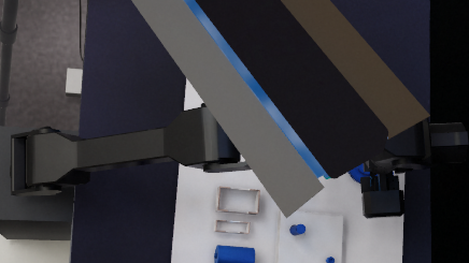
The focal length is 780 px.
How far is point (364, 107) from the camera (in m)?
0.56
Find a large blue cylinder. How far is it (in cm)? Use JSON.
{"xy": [232, 253], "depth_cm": 118.4}
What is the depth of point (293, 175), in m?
0.56
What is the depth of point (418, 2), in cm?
139.5
